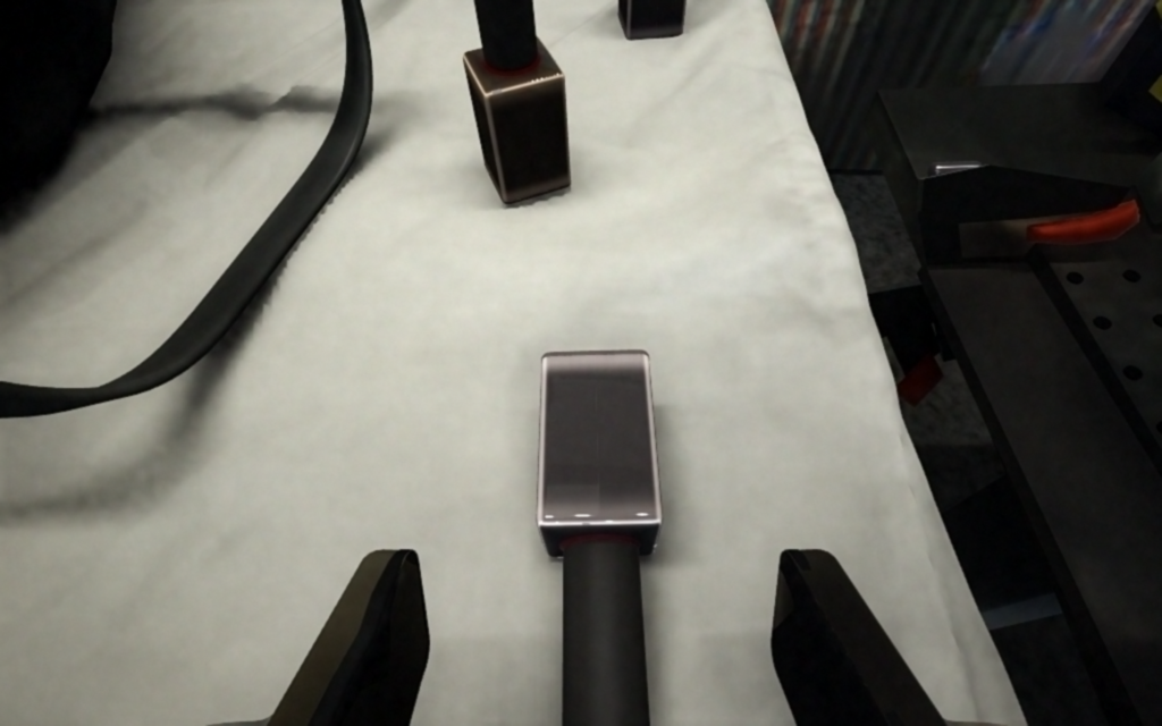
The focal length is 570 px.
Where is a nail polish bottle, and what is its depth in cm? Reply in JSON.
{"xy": [601, 497], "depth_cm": 12.0}
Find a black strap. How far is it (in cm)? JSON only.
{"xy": [150, 371], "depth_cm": 15.1}
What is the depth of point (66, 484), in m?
0.157
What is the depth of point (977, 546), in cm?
48.7
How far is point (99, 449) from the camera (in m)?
0.163
